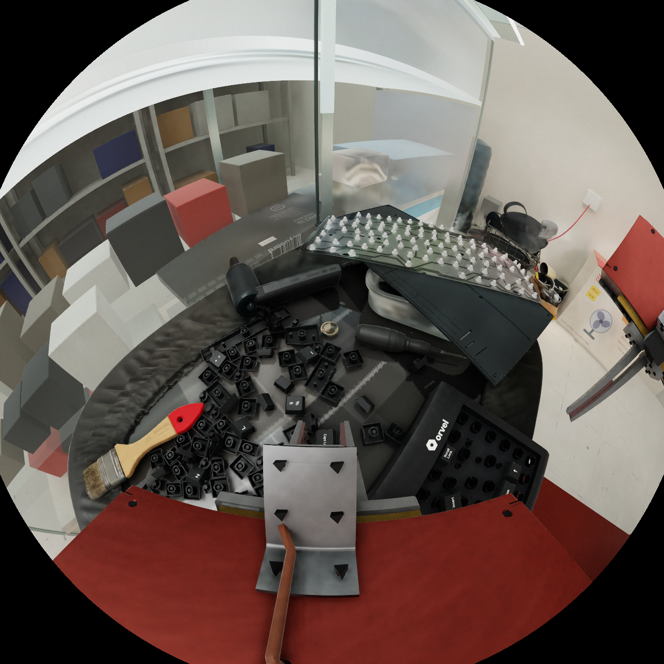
is it lined up with the black screwdriver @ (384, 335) within 4 centimeters or not
1. No
2. Yes
1

Does the end effector need a leftward or rightward shift to align with the black keyboard bottom case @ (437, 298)?
1. right
2. left
1

In your own frame, how far and which ways do you need to move to touch point (287, 269)?
1. 5.5 centimeters to the left, 14.7 centimeters down, 17.5 centimeters forward
2. 5.5 centimeters to the right, 14.7 centimeters up, 17.5 centimeters forward
3. 5.5 centimeters to the right, 14.7 centimeters down, 17.5 centimeters forward
4. 5.5 centimeters to the left, 14.7 centimeters up, 17.5 centimeters forward
4

How far forward along the approach axis does the black screwdriver sit relative to the gripper's fingertips?
1. 12.9 centimeters
2. 7.5 centimeters
2

In this wrist-cam shot, should you move up or down to point straight at the black keyboard bottom case?
1. up
2. down
1

